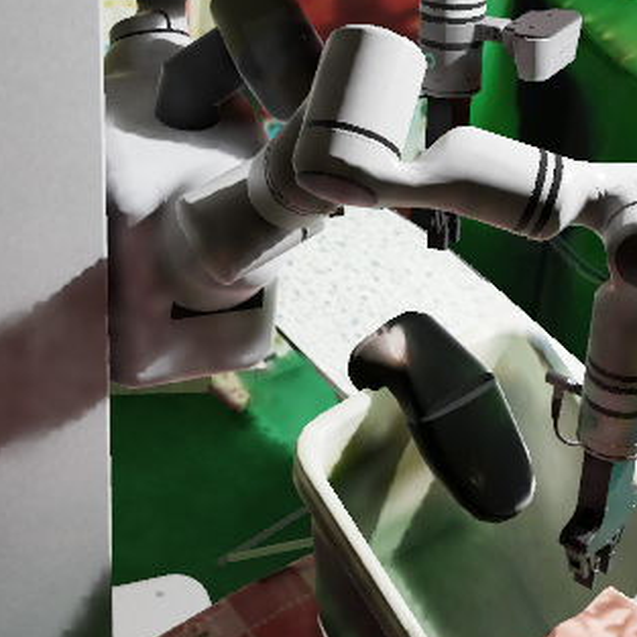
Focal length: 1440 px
Along the camera's viewing axis, pixel (522, 379) is 1.46 m out.
From the lens, pixel (192, 513) is about 2.60 m away.
A string stretched from pixel (190, 517) to pixel (448, 585) would measure 1.10 m.
The distance from the camera to pixel (151, 94) is 1.41 m.
